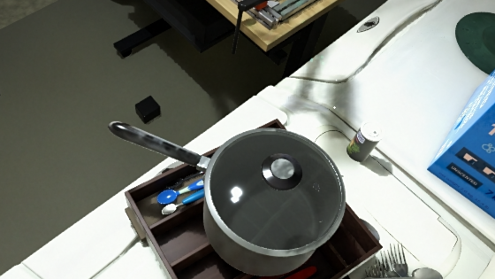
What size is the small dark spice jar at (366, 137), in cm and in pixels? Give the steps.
Actual size: about 8.8 cm
Edge pixels: (350, 158), (378, 123)
Size in the image = sqrt((378 - 350)^2 + (158 - 123)^2) = 45 px
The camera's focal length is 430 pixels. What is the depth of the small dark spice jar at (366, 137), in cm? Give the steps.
Depth = focal length * actual size / size in the image = 430 * 8.8 / 45 = 84.1 cm
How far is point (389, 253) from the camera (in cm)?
74.8
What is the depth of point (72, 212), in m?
1.619
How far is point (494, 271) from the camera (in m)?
0.749
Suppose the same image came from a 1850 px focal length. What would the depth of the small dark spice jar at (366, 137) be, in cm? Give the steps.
Depth = focal length * actual size / size in the image = 1850 * 8.8 / 45 = 361.8 cm
